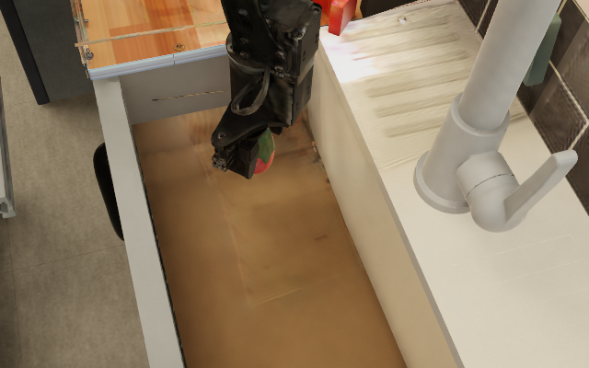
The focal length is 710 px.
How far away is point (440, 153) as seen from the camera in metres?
0.425

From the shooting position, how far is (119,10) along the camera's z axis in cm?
53.4

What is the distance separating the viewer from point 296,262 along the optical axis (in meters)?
0.549

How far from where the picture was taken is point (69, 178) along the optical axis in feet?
3.527

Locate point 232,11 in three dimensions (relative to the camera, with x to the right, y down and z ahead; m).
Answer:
(-0.034, -0.094, 0.386)

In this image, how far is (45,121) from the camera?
1131 millimetres

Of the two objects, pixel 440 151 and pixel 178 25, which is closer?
pixel 440 151

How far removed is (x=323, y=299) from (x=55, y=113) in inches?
29.94

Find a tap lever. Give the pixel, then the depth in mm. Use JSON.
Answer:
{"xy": [502, 213], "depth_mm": 392}

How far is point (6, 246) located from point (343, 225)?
0.628 meters

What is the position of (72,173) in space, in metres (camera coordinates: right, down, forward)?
(-0.339, -0.016, 1.081)

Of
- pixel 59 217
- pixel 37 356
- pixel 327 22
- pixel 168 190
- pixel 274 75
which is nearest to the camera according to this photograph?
pixel 274 75

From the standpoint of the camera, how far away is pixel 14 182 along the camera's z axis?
1067mm

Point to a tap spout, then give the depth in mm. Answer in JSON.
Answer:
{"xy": [522, 30], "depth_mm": 332}

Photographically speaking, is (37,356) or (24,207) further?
(24,207)

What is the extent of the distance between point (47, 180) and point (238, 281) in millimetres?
634

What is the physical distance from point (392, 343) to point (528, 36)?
0.257 meters

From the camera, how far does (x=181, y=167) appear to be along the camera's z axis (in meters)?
0.589

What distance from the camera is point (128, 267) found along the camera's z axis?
39.40 inches
